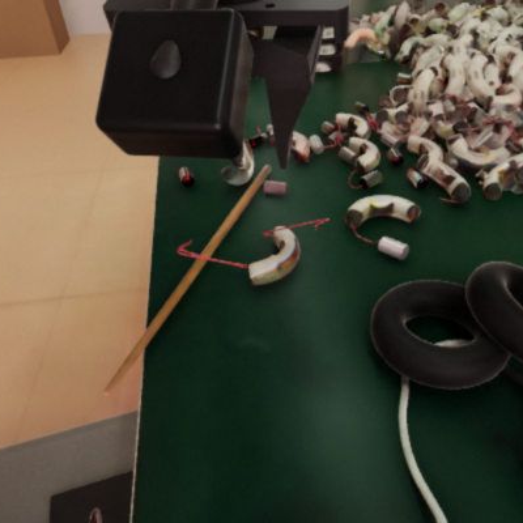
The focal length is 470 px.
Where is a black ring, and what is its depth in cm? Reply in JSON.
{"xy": [391, 310], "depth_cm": 25.0}
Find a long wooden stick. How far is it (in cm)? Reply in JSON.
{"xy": [179, 292], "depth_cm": 29.0}
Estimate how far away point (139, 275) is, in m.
1.455
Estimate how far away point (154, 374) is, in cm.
24.7
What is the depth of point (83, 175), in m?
1.962
